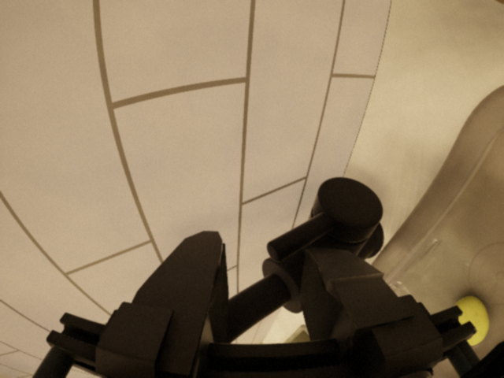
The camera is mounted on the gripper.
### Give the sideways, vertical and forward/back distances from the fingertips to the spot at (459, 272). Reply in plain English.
16.3cm right, 5.8cm down and 3.3cm forward, gripper frame.

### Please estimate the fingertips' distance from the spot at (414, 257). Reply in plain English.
15.5cm away.

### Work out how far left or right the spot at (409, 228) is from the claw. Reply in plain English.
It comes to 7.5cm right.

